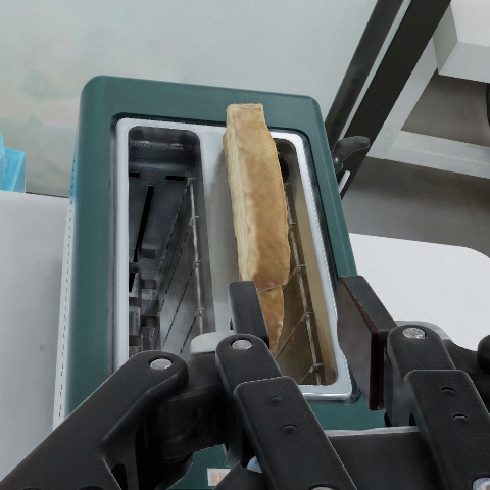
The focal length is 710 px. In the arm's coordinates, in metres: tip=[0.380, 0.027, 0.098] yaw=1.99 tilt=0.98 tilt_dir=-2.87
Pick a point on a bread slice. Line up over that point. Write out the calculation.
Bread slice: at (267, 195)
Spot straight below the gripper: (240, 409)
Error right in the image ≈ 0.006 m
Error up in the image ≈ 0.066 m
Image right, in the arm's axes = (cos(yaw), sin(yaw)) = (cos(1.99), sin(1.99)) = (-0.407, 0.913)
Image up, in the arm's axes = (-sin(yaw), cos(yaw)) = (-0.913, -0.407)
Move = error right × image right + error up × image up = 0.006 × (-0.407, 0.913) + 0.066 × (-0.913, -0.407) = (-0.063, -0.021) m
New position = tip + move = (0.380, 0.027) + (-0.063, -0.021) = (0.317, 0.006) m
Distance to move = √((-0.063)² + (-0.021)²) = 0.066 m
Already lined up (within 0.02 m)? 0.066 ≥ 0.02, so no
